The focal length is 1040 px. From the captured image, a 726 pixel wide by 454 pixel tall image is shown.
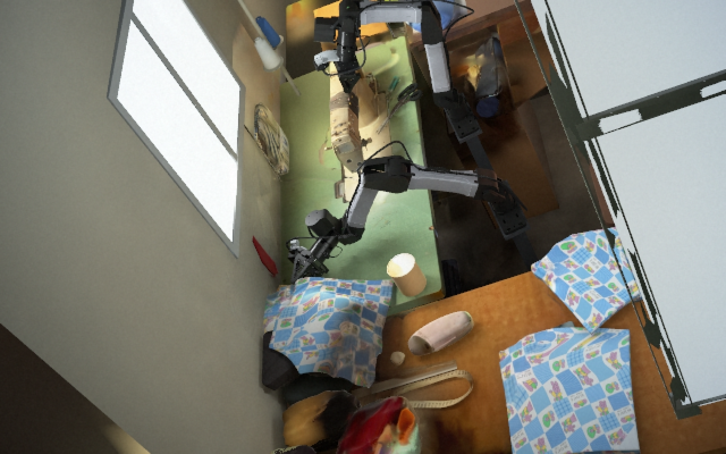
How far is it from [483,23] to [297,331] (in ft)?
4.921

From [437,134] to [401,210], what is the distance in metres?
1.015

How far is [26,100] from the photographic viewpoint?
7.022 ft

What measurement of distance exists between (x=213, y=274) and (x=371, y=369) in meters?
0.490

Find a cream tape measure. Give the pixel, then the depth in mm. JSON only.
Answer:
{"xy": [437, 403], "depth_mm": 2702}

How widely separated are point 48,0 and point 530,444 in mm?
1530

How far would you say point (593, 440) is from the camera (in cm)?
242.6

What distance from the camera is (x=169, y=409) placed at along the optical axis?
7.482ft

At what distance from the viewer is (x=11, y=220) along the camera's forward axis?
6.384 feet

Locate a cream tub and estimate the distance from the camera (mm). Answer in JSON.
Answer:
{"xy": [406, 279], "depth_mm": 2890}

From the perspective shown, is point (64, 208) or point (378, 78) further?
point (378, 78)

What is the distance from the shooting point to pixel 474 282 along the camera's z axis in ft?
12.726

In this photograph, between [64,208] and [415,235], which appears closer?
[64,208]

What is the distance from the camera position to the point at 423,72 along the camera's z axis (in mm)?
3934

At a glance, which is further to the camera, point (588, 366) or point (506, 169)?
point (506, 169)

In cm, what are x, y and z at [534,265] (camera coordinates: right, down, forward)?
(46.3, 10.2, 280.0)

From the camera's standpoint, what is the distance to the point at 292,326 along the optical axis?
2.865m

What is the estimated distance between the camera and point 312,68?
3.943 metres

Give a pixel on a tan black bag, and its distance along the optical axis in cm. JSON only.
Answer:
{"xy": [329, 420], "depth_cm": 267.7}

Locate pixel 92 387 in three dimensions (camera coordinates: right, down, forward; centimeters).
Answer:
(-52.5, 31.2, 201.7)
